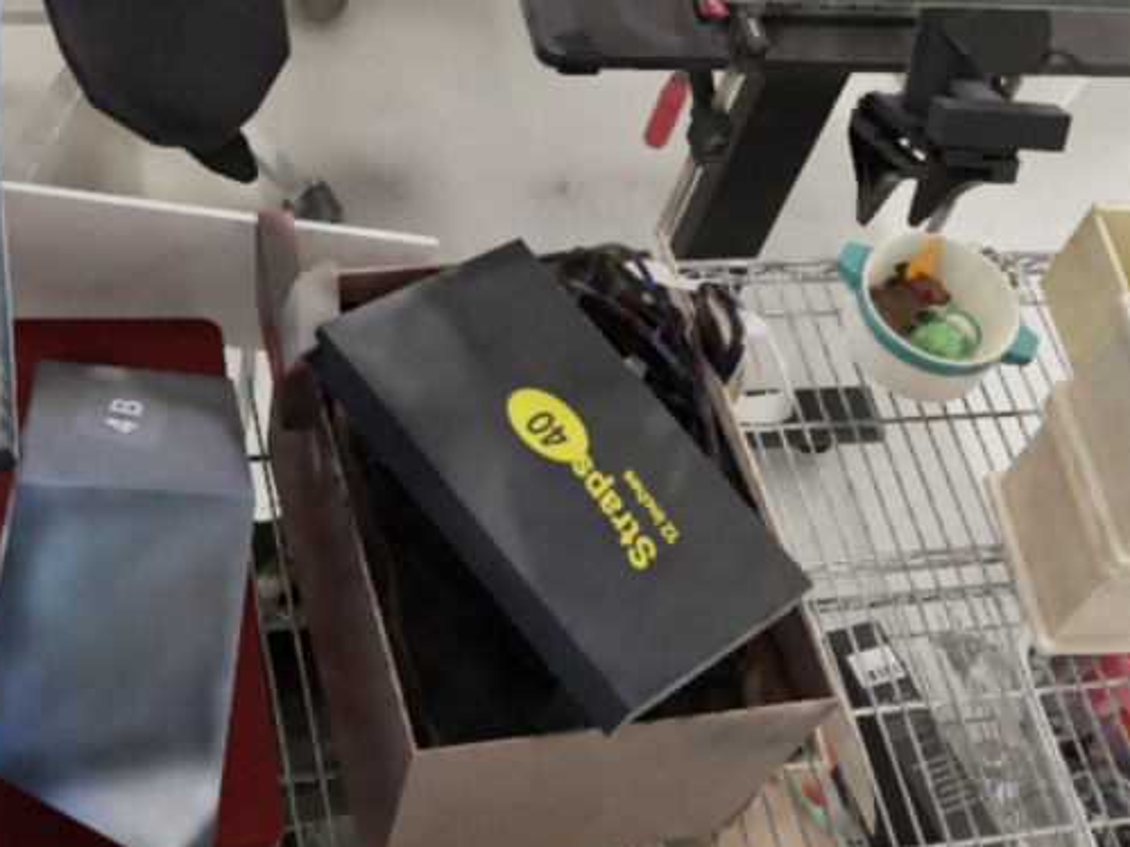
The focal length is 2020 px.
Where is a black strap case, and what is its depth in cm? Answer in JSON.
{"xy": [641, 506], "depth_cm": 108.9}
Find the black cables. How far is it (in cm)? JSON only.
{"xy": [691, 388], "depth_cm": 120.5}
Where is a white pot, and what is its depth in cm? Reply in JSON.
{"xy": [1004, 343], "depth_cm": 152.4}
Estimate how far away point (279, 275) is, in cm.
115.1
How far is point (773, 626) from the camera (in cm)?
117.0
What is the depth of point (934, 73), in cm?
136.5
